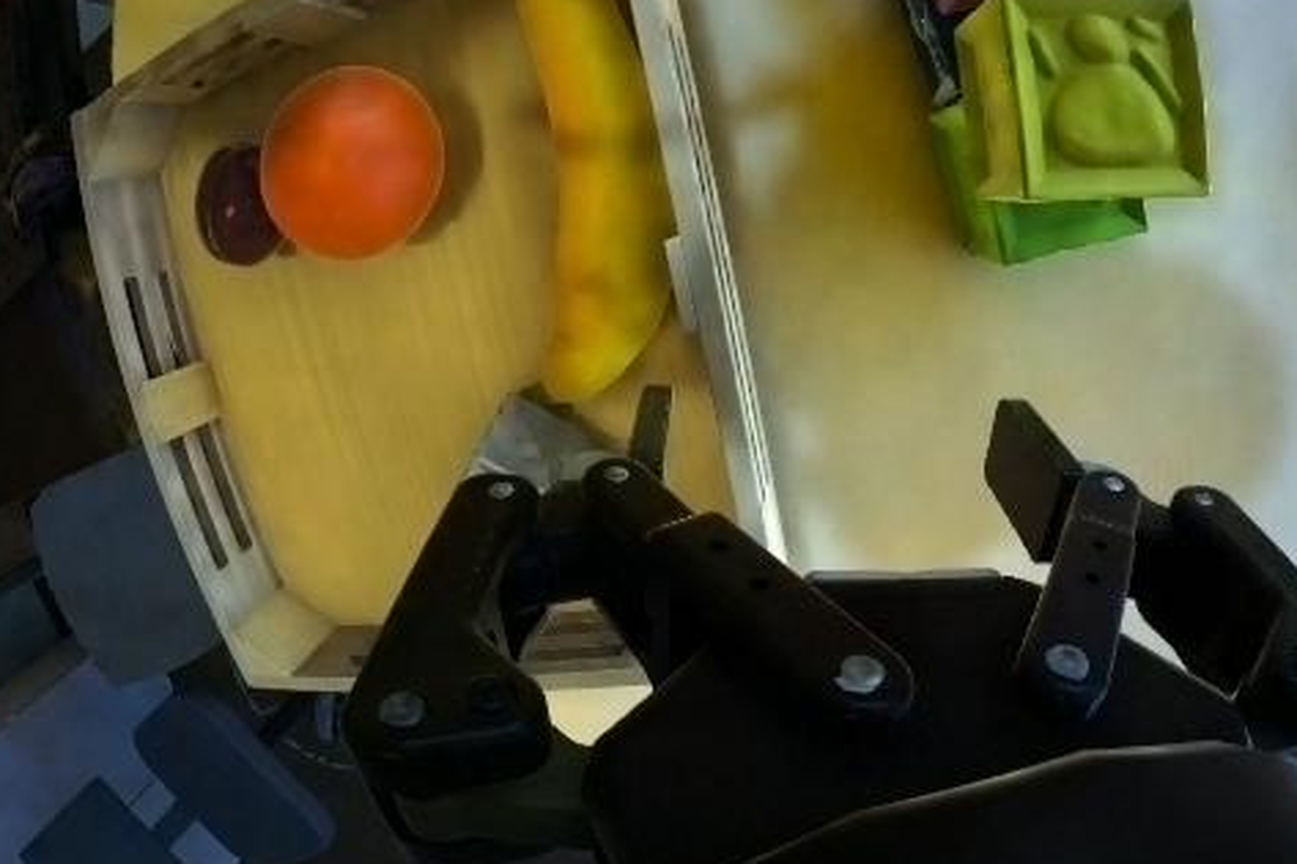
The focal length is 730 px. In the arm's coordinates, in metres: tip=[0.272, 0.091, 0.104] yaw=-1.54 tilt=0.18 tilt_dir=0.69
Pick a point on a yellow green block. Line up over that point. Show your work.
Yellow green block: pixel (1048, 67)
Where the gripper would land: (819, 331)
Gap right in the picture ≈ 0.049 m
Gap up in the picture ≈ 0.090 m
Picture right, in the arm's axes = (cos(yaw), sin(yaw)) = (cos(-1.54), sin(-1.54)) = (0.031, -1.000)
Picture up, in the arm's axes = (-sin(yaw), cos(yaw)) = (1.000, 0.031)
Move = gap right * picture right + gap up * picture up = 0.049 * (0.031, -1.000) + 0.090 * (1.000, 0.031) = (0.092, -0.046) m
Goal = tip + move = (0.272, 0.091) + (0.092, -0.046) = (0.364, 0.045) m
Distance to move = sqrt(0.092^2 + (-0.046)^2) = 0.103 m
Already lined up (within 0.02 m)? 0.103 >= 0.02, so no
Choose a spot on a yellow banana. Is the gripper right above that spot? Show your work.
Yellow banana: pixel (596, 86)
Where the gripper would land: (819, 331)
Gap right in the picture ≈ -0.076 m
Gap up in the picture ≈ 0.087 m
Picture right, in the arm's axes = (cos(yaw), sin(yaw)) = (cos(-1.54), sin(-1.54)) = (0.031, -1.000)
Picture up, in the arm's axes = (-sin(yaw), cos(yaw)) = (1.000, 0.031)
Move = gap right * picture right + gap up * picture up = -0.076 * (0.031, -1.000) + 0.087 * (1.000, 0.031) = (0.085, 0.079) m
Goal = tip + move = (0.272, 0.091) + (0.085, 0.079) = (0.357, 0.170) m
Distance to move = sqrt(0.085^2 + 0.079^2) = 0.116 m
Lined up (within 0.02 m)? 0.116 >= 0.02, so no
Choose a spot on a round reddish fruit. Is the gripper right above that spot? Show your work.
Round reddish fruit: pixel (324, 179)
Where the gripper would land: (819, 331)
Gap right in the picture ≈ -0.162 m
Gap up in the picture ≈ 0.061 m
Picture right, in the arm's axes = (cos(yaw), sin(yaw)) = (cos(-1.54), sin(-1.54)) = (0.031, -1.000)
Picture up, in the arm's axes = (-sin(yaw), cos(yaw)) = (1.000, 0.031)
Move = gap right * picture right + gap up * picture up = -0.162 * (0.031, -1.000) + 0.061 * (1.000, 0.031) = (0.056, 0.164) m
Goal = tip + move = (0.272, 0.091) + (0.056, 0.164) = (0.328, 0.255) m
Distance to move = sqrt(0.056^2 + 0.164^2) = 0.173 m
Lined up (within 0.02 m)? 0.173 >= 0.02, so no
